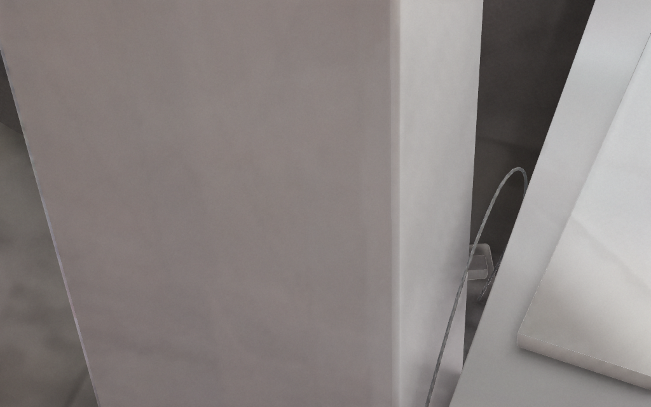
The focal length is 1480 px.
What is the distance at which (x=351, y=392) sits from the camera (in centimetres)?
119.0

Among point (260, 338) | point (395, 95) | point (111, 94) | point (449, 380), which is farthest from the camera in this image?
point (449, 380)

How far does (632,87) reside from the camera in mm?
1394

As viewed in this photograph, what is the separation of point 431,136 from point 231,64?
20.8 cm

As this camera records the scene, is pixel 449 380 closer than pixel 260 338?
No

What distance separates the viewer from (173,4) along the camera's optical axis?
3.010ft

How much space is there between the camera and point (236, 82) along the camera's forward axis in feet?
3.134

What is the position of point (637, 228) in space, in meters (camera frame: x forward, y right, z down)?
(1.280, 0.270, 0.022)

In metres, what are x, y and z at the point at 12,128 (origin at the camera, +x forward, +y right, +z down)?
(1.882, -0.399, -0.096)

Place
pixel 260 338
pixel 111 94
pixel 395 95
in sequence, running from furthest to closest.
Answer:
pixel 260 338
pixel 111 94
pixel 395 95

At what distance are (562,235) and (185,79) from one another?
1.459 ft

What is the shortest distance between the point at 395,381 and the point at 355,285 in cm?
11.7

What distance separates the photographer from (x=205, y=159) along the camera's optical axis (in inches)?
40.23

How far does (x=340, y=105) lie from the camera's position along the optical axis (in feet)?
3.096

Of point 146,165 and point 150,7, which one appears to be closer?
point 150,7

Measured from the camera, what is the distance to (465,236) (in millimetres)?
1434

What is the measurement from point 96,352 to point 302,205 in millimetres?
312

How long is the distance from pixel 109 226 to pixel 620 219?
456mm

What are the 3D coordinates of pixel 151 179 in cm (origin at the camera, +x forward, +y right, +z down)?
(105.5, -12.4, -1.7)

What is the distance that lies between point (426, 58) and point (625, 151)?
39.6cm

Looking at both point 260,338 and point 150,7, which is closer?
point 150,7

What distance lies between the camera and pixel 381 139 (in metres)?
0.957

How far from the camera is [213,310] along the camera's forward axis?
3.795 ft
